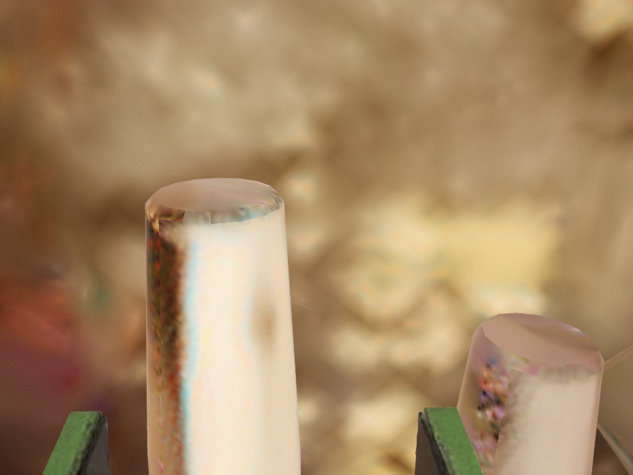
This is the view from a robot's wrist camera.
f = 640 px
Prompt: Tell me the gap between the fingertips and point (537, 460).
Response: Approximately 2.9 in.

Prompt: You're trying to reach point (531, 433). Move left or right?
Response: Right.

Prompt: What direction, left or right, puts the gripper in line with point (548, 340)?
Response: Right.

Prompt: What depth does the camera see point (548, 340) at?
Response: Approximately 6.9 in.

Prompt: Tell me the along-axis distance from the gripper's tips to point (531, 433).
Response: Approximately 0.3 in.

